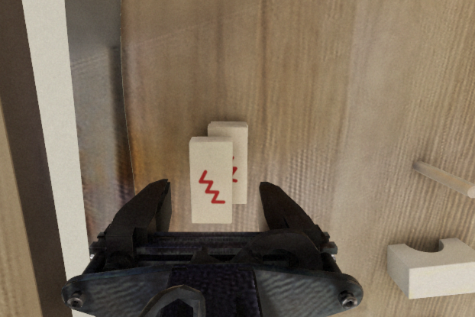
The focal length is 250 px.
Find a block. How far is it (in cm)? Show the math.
Position in the image: (211, 181)
Opposite edges: (210, 136), (210, 222)
Size in pixels = 222 - 136 = 86 px
Physical size ≈ 6.1 cm
Depth = focal length * physical size / size in pixels = 250 * 6.1 / 86 = 17.7 cm
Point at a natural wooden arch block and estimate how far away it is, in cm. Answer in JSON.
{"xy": [411, 266], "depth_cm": 20.0}
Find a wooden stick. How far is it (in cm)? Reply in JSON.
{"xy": [459, 182], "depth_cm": 16.9}
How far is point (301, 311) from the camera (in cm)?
8.6
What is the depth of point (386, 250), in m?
0.228
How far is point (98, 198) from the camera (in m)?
0.226
